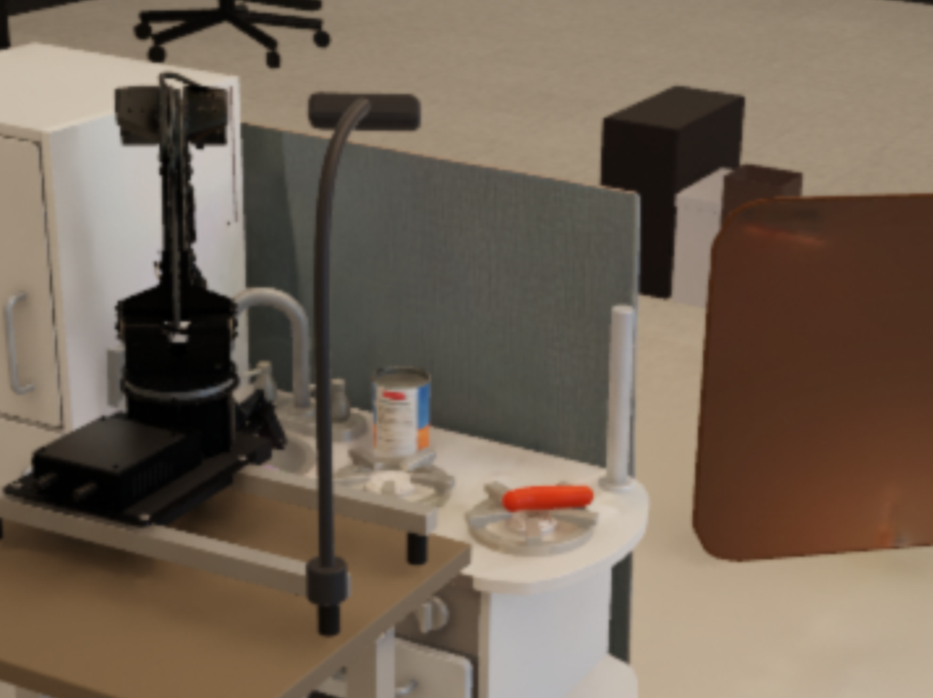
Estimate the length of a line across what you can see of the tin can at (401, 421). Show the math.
Real size ≈ 10.4 cm
Edge pixels: (401, 365), (401, 454)
Size in pixels = 454 - 365 = 89 px
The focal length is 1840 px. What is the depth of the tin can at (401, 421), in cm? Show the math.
Distance = focal length · real size / size in pixels = 1840 · 10.4 / 89 = 215.0 cm
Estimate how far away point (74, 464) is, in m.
1.525
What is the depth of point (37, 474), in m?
1.542
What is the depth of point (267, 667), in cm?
142.2
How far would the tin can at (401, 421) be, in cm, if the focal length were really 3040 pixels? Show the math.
Distance = focal length · real size / size in pixels = 3040 · 10.4 / 89 = 355.2 cm
